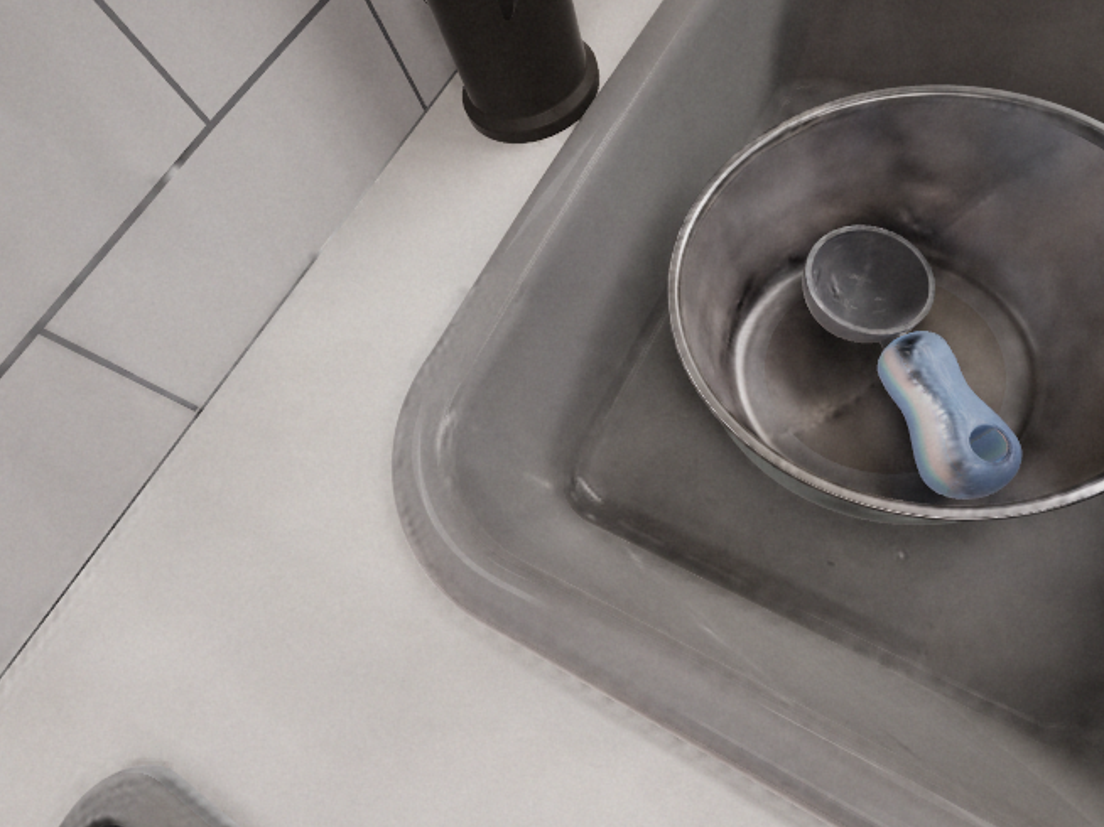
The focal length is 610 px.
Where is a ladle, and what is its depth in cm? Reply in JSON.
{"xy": [866, 287], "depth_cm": 19.0}
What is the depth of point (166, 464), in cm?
14.0
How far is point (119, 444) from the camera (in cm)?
13.1
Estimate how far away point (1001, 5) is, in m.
0.186
